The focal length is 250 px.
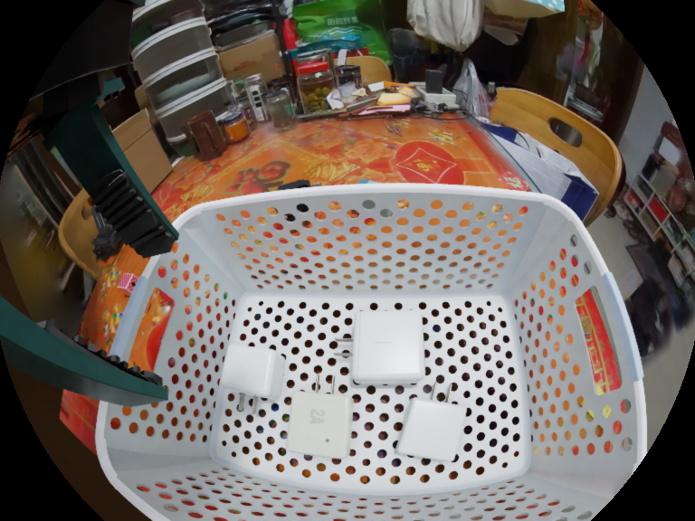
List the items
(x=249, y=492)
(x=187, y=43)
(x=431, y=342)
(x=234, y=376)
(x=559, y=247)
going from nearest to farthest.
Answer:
1. (x=249, y=492)
2. (x=559, y=247)
3. (x=234, y=376)
4. (x=431, y=342)
5. (x=187, y=43)

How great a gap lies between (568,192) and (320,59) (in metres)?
0.658

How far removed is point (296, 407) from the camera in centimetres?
15.5

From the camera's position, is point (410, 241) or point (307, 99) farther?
point (307, 99)

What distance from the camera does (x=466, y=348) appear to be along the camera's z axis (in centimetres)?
18.7

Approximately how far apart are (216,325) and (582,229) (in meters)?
0.301

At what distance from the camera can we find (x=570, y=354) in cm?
11.0

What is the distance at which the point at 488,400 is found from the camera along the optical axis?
156 millimetres

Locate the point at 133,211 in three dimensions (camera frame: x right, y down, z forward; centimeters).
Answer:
(-9.1, -2.1, 7.5)

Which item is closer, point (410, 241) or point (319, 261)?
point (410, 241)

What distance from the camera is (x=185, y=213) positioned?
164 millimetres

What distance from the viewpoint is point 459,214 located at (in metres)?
0.156

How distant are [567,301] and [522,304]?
59 mm

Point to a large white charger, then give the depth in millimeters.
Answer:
[398, 345], 173 millimeters

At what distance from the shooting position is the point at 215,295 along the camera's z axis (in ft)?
0.664

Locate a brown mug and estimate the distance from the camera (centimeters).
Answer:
(207, 144), 50.1 centimeters

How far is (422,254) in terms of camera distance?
188mm

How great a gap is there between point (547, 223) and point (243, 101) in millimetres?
681

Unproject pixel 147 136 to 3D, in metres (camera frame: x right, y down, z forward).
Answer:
(-0.504, -0.314, 0.418)

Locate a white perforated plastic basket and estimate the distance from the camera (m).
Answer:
[556, 218], 0.134 m
